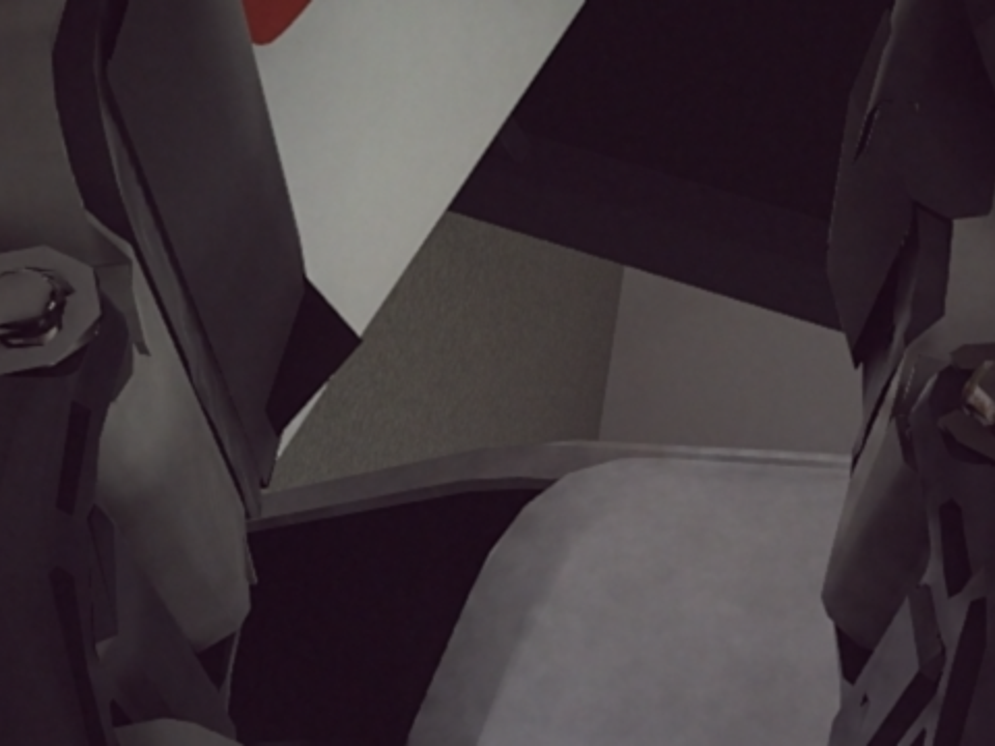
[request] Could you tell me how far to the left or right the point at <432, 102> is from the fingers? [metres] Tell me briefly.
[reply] 0.034 m left.
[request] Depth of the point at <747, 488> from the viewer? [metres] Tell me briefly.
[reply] 0.294 m from the camera.
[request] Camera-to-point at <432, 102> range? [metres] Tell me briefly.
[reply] 0.291 m or so.
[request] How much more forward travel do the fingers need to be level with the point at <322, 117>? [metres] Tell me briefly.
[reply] Estimated 0.067 m.
